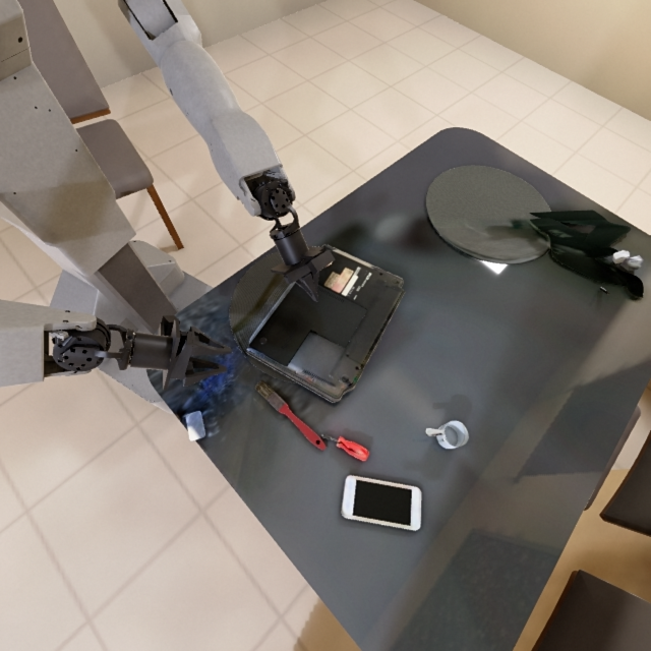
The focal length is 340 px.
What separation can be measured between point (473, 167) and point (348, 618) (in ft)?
3.906

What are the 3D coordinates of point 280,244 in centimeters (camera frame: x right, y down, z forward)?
(-8.7, -15.5, 64.1)

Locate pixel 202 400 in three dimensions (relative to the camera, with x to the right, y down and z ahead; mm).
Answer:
(-255, 156, 698)

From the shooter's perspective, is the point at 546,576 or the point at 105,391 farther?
the point at 105,391

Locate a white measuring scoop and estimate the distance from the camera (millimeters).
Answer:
(460,437), 685 millimeters

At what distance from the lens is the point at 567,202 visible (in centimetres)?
102.4

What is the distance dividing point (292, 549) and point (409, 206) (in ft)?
2.914

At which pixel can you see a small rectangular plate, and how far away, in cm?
[193,419], 67.6 cm

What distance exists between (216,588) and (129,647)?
0.298 metres

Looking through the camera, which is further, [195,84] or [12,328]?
[195,84]

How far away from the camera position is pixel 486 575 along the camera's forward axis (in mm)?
595

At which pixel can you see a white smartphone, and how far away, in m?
[365, 493], 0.631 m

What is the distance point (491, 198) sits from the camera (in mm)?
1008

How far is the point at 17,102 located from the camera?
53.4 cm

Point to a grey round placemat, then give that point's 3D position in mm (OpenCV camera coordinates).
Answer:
(487, 220), at (469, -304, 968)

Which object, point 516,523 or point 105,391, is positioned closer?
point 516,523

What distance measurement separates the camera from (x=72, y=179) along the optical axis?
66.4 centimetres

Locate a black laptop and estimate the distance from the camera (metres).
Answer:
[329,373], 0.697 metres

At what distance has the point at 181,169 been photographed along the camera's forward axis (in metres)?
2.053

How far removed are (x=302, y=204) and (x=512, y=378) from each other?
1.586m

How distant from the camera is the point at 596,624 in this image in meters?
0.722

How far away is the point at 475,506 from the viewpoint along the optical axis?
2.108ft
